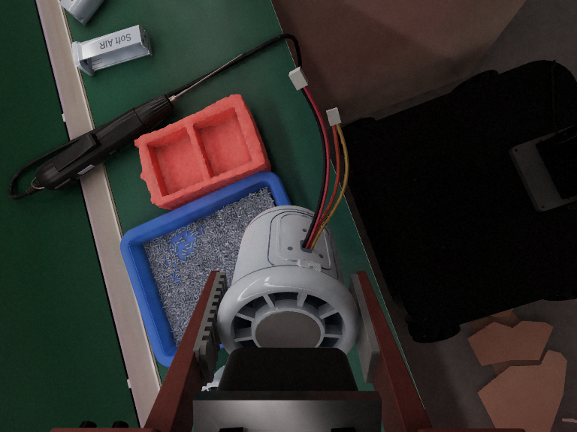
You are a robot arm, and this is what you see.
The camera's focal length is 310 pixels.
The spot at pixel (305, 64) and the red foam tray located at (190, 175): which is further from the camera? spot at pixel (305, 64)
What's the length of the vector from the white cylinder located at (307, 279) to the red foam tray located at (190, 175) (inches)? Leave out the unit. 13.1
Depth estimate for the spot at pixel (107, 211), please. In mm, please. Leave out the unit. 430
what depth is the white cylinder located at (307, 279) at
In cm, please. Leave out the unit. 10.8
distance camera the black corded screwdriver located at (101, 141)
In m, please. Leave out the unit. 0.404
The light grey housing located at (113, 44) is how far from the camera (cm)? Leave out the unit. 42.6
